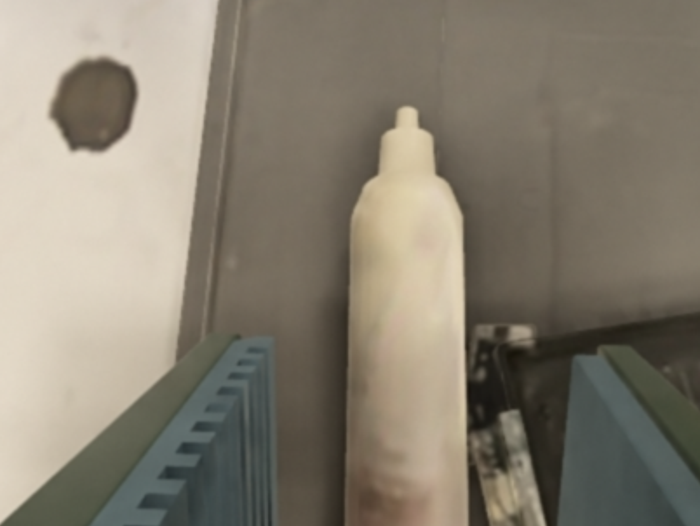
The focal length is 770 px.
point [284, 13] left/right from fingers - 24 millimeters to the left.
gripper lateral delta to point [443, 129] - 5 millimeters to the right.
jaw tips to point [443, 129] forward along the tool axis - 61 millimeters.
camera range to point [641, 114] - 138 millimeters.
camera-to-point [284, 13] distance - 142 millimeters.
sideways and up-down TCP shift to point [641, 114] - 40 millimeters to the right; 36 millimeters up.
